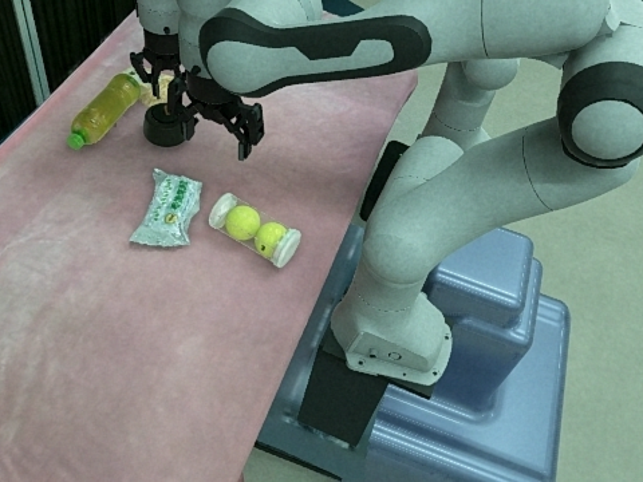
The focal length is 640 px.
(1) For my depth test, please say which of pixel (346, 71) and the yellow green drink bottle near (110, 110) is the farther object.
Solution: The yellow green drink bottle near (110, 110).
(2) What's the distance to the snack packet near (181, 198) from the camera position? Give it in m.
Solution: 1.25 m.
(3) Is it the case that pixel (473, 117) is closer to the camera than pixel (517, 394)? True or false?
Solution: True.
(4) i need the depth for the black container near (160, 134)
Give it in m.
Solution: 1.35 m.
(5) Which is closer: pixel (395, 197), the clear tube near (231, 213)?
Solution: Pixel (395, 197).
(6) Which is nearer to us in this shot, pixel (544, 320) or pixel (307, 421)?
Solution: Pixel (307, 421).
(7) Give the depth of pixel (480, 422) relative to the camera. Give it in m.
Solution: 1.48 m.
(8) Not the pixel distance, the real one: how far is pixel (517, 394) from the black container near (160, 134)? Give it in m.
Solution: 1.02 m.
